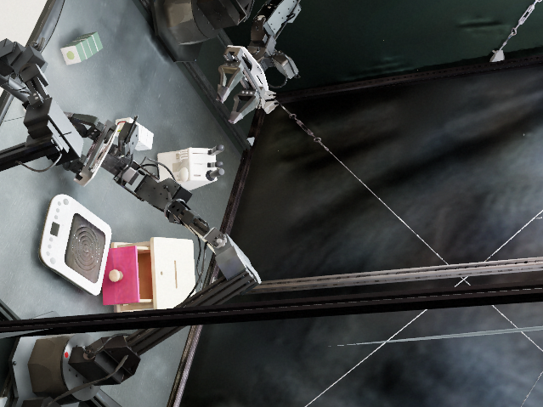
how far is it the spot at [386, 162] to the white stove at [73, 250]
Answer in metres. 0.84 metres
I want the one farther from the camera, the white stove at [73, 250] or the spot at [398, 2]. The spot at [398, 2] is farther.
Is the spot at [96, 57] more than 5 metres from where the picture was taken? Write 1 for yes and 0 for no. 0
Between the spot at [96, 378] and the spot at [376, 337], how far is it in metres? Best guess: 0.63 metres.
What depth would a depth sensor at the camera report for the spot at [386, 162] in metres? 2.90 metres.
Along the viewing direction, how far away is the spot at [376, 337] in metres? Around 2.58 metres.
